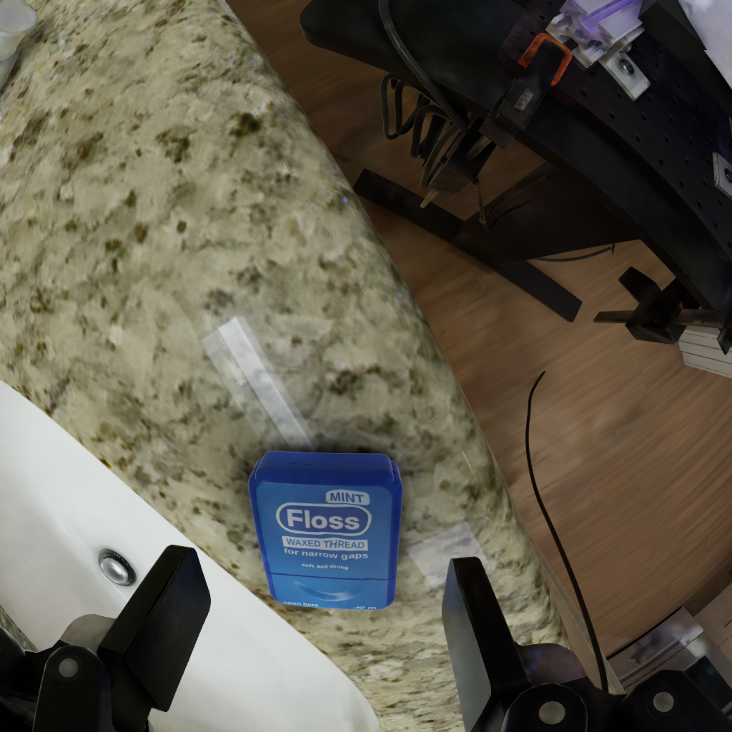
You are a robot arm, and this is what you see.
Please determine whether the power cord @ 571,575 is closer to the camera than pixel 37,456. (yes/no)
=> no
I'd like to know which is nearer the camera: pixel 518,455 or pixel 7,334. Answer in a sentence.
=> Weighing pixel 518,455 against pixel 7,334 for camera distance, the nearer is pixel 7,334.
Camera distance of the blue floss box @ 335,547 in millimetres? Answer in a sentence.
=> The distance from the camera to the blue floss box @ 335,547 comes out to 87 millimetres.
what depth is pixel 154,129 at
Use millimetres. Answer in a sentence.
=> The camera depth at pixel 154,129 is 81 millimetres.
If I'm looking through this camera, how far away is pixel 648,157 in millimetres? Answer in a sentence.
=> From where the picture was taken, pixel 648,157 is about 171 millimetres away.
